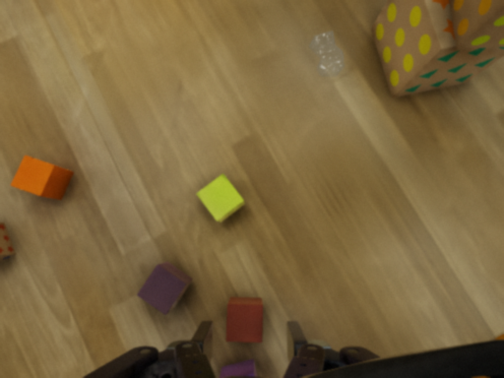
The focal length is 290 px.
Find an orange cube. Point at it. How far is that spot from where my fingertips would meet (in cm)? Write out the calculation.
Where the fingertips would meet: pixel (249, 338), depth: about 18.7 cm
Orange cube: pixel (47, 177), depth: about 22.3 cm
Forward = object depth - fingertip depth = 22.3 - 18.7 = 3.6 cm
Right of the fingertips: about -15.3 cm
Down from the fingertips: about -10.4 cm
Straight-line distance = sqrt(forward^2 + right^2 + down^2) = sqrt(3.6^2 + (-15.3)^2 + (-10.4)^2) = 18.8 cm
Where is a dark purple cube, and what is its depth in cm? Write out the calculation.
Location: (160, 289)
Edges: (152, 305), (177, 268)
Size in pixels = sqrt((177 - 152)^2 + (305 - 268)^2) = 45 px
Real size: about 3.1 cm
Depth = focal length * real size / size in pixels = 290 * 3.1 / 45 = 20.0 cm
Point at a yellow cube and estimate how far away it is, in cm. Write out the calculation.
Location: (220, 198)
Edges: (209, 183), (232, 213)
Size in pixels = sqrt((232 - 209)^2 + (213 - 183)^2) = 38 px
Real size: about 2.9 cm
Depth = focal length * real size / size in pixels = 290 * 2.9 / 38 = 22.1 cm
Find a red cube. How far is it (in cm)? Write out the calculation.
Location: (240, 308)
Edges: (244, 297), (244, 342)
Size in pixels = 342 - 297 = 45 px
Real size: about 3.1 cm
Depth = focal length * real size / size in pixels = 290 * 3.1 / 45 = 20.0 cm
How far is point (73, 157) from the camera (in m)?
0.251
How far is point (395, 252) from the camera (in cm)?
23.9
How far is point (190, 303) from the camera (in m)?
0.233
